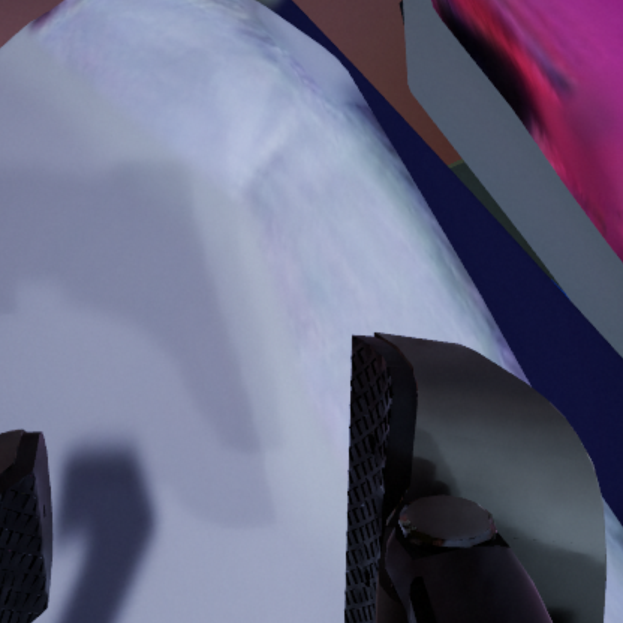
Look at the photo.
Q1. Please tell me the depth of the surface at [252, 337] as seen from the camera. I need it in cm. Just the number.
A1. 17.7

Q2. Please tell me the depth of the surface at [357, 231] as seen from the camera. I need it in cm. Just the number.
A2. 19.0

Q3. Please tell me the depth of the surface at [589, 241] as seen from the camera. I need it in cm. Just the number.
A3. 26.8

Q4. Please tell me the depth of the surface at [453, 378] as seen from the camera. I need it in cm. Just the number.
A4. 8.3

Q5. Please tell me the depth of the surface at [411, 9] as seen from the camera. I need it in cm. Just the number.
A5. 29.6

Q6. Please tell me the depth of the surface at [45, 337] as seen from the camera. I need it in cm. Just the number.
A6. 17.8

